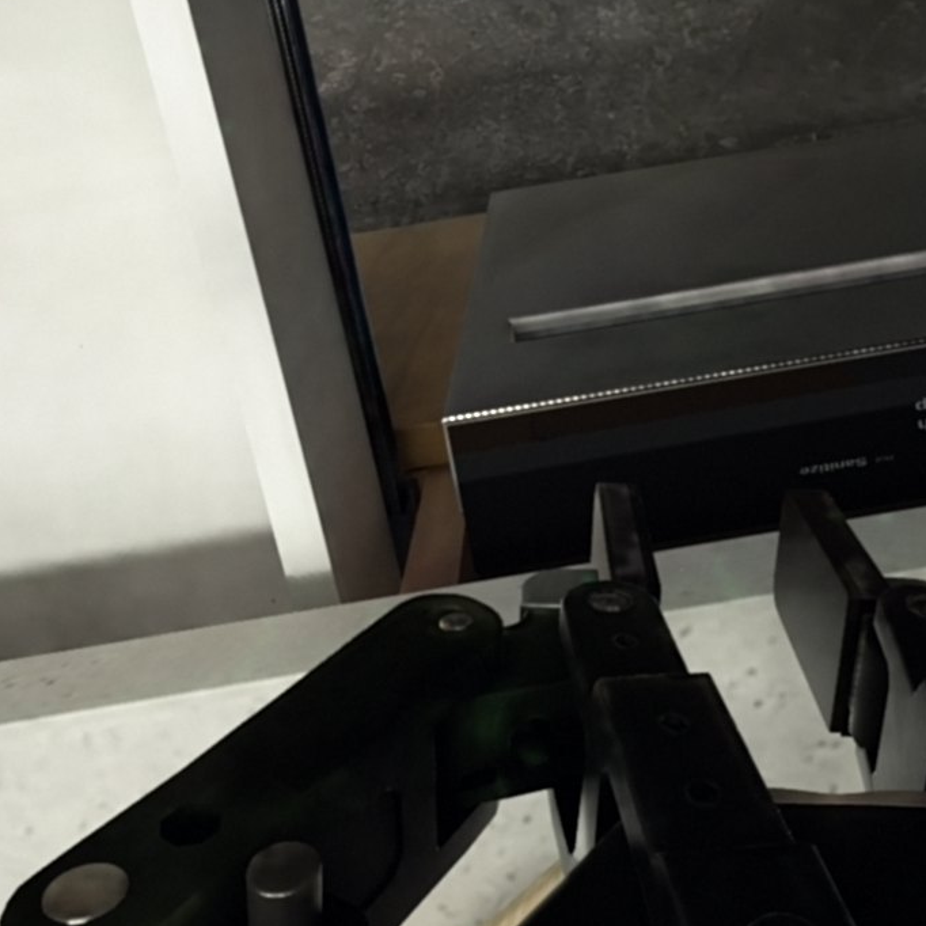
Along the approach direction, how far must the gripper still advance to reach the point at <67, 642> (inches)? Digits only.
7.4
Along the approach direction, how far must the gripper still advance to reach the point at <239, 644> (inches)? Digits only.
1.9
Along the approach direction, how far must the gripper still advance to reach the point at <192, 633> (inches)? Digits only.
2.2
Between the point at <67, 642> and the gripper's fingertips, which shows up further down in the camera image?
the point at <67, 642>
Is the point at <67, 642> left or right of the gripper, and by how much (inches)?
8.2 to the left
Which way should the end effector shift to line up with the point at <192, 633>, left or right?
left
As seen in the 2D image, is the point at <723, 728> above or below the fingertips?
below
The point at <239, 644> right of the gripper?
no
